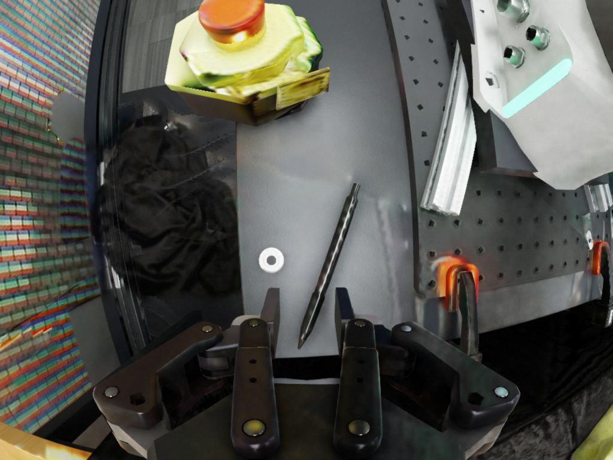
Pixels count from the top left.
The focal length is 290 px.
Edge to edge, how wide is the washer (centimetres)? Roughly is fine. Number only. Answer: 2
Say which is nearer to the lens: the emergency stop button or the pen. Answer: emergency stop button
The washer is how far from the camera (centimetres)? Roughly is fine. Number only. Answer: 24
